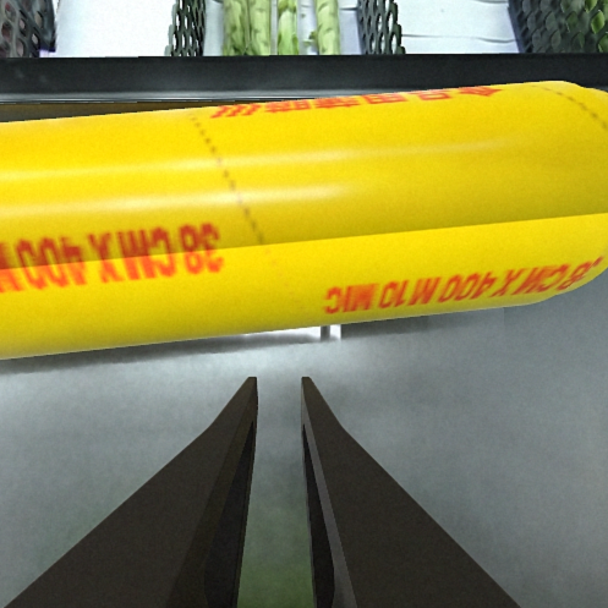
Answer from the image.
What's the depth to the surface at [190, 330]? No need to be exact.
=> Approx. 10 centimeters.
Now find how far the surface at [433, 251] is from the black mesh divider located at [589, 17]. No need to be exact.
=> Approx. 63 centimeters.
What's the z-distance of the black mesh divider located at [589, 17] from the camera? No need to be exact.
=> Approx. 43 centimeters.
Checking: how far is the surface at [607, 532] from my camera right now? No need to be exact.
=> Approx. 16 centimeters.
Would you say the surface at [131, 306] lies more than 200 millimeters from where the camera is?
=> No.
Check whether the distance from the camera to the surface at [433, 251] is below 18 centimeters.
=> Yes.
